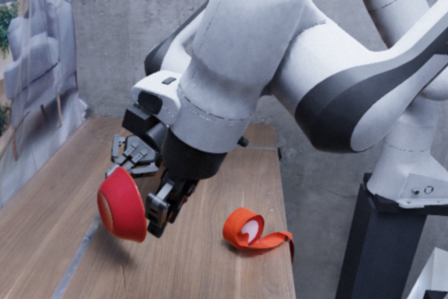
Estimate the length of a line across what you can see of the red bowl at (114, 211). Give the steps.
Physical span ≈ 14.0 cm
Edge pixels: (111, 173), (130, 240)
Span in pixels = √((130 − 111)² + (240 − 173)²) = 70 px
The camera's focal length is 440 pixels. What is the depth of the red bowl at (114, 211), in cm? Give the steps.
Distance = focal length × physical span ÷ span in pixels = 440 × 14.0 ÷ 70 = 88.0 cm
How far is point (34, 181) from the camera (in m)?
1.292
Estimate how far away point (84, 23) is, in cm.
162.9
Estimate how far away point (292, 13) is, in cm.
38.6
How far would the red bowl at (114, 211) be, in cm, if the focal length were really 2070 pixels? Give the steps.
Distance = focal length × physical span ÷ span in pixels = 2070 × 14.0 ÷ 70 = 414.0 cm
